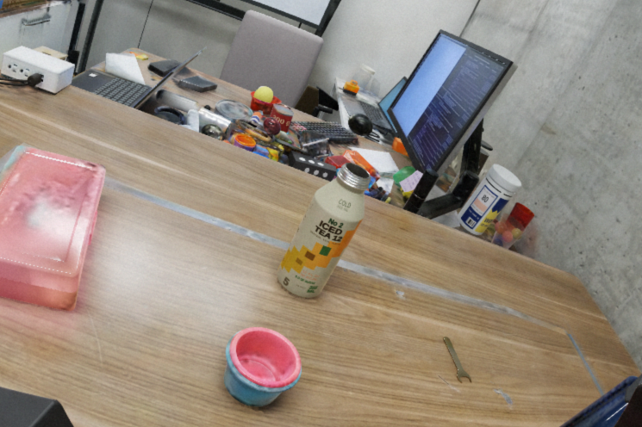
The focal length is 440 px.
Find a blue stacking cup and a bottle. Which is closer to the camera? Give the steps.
Blue stacking cup: at (247, 392), depth ~ 37.3 cm
Bottle: at (322, 232), depth ~ 51.1 cm
Depths: 37.3 < 51.1
Answer: blue stacking cup
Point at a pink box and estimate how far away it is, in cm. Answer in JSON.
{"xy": [40, 243], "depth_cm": 36.3}
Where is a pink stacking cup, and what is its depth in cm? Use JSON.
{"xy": [270, 354], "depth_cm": 42.6}
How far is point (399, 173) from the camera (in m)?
1.346
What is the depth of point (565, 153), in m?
1.304
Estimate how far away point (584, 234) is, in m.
1.109
